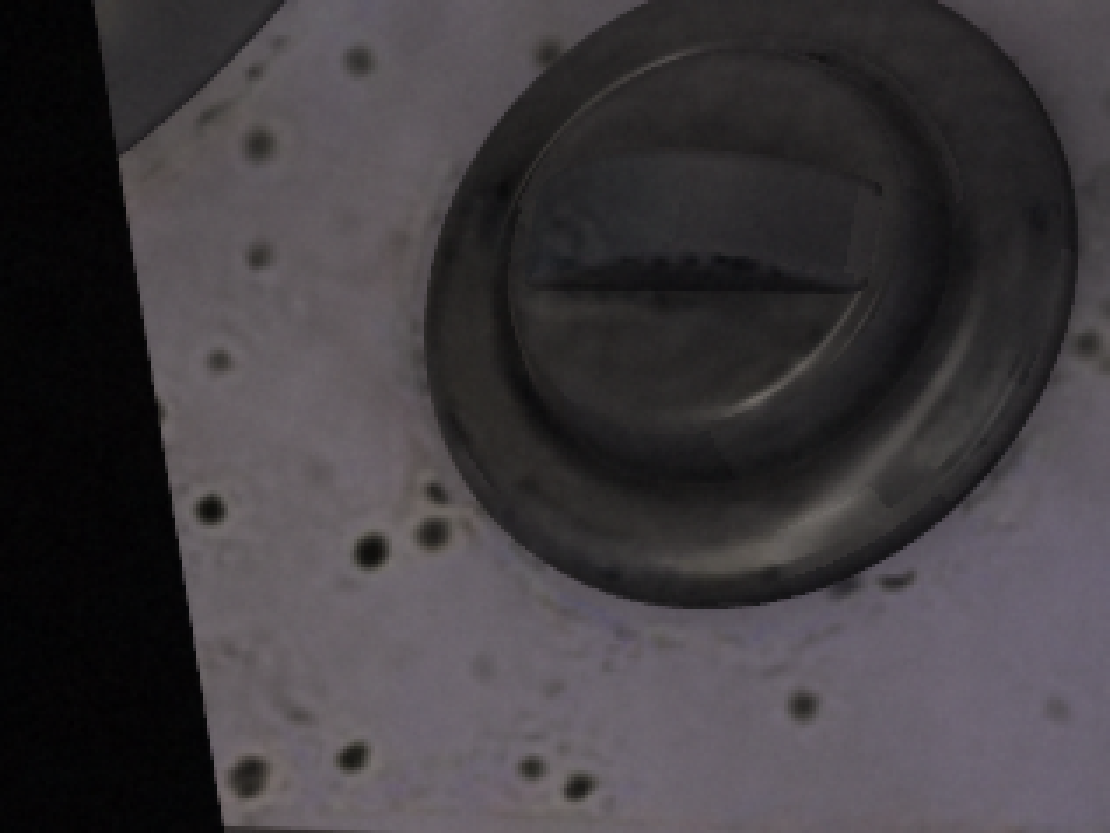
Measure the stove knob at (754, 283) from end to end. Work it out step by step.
True size ~ 5.6 cm
Endpoints: (507, 531), (997, 42)
Apparent size = sqrt((997 - 507)**2 + (531 - 42)**2) = 692 px
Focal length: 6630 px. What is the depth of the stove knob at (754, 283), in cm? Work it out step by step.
Distance = focal length * true size / apparent size = 6630 * 5.6 / 692 = 53.7 cm
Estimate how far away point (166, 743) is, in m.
0.271
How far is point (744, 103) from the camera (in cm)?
53.3
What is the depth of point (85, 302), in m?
0.267
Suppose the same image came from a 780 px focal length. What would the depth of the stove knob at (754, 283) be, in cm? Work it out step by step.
Distance = focal length * true size / apparent size = 780 * 5.6 / 692 = 6.3 cm
